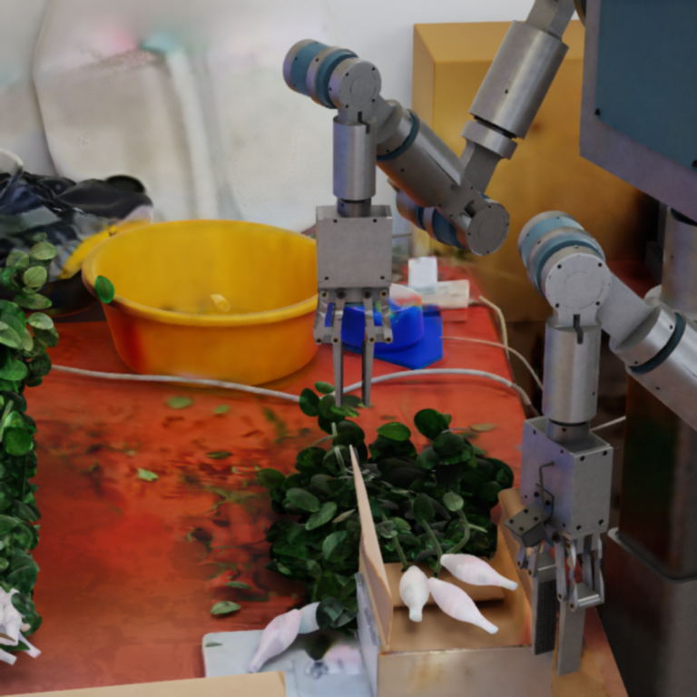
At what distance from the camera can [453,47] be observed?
3.474 metres

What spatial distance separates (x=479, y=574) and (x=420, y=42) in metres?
1.380

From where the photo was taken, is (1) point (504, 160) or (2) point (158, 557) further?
(1) point (504, 160)

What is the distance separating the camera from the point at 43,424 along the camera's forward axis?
3.007 metres

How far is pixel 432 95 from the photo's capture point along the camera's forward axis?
11.289 feet

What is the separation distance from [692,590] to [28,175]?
1.411 m

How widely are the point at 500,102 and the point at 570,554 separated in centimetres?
81.9

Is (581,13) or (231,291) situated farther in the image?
(231,291)

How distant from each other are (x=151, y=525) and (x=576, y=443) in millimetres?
915

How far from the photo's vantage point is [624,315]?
1.970m

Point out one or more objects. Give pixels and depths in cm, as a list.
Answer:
- white cable [172, 378]: 310.1 cm
- leafy plant stem [437, 546]: 247.1 cm
- off-white rectangular block [446, 300]: 332.4 cm

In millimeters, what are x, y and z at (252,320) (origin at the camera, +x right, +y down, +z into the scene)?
(-126, -36, 3003)

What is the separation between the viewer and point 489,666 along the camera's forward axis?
2.311 metres

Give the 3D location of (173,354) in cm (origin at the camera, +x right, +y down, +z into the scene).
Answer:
(-23.4, 0.8, 307.1)

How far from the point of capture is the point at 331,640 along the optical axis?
247.2 centimetres

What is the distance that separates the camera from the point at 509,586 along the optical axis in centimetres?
233.1

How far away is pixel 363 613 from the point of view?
242.6cm

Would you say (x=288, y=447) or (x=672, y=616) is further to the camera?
(x=288, y=447)
